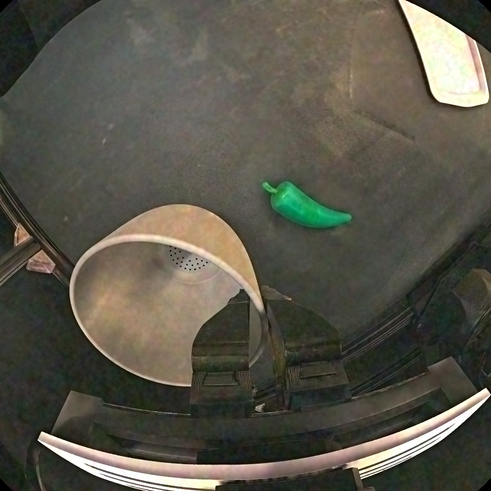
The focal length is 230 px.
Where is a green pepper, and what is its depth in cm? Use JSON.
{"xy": [293, 203], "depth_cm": 19.5}
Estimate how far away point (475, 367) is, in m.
0.291
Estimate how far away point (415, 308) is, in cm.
26.3
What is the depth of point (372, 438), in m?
0.063
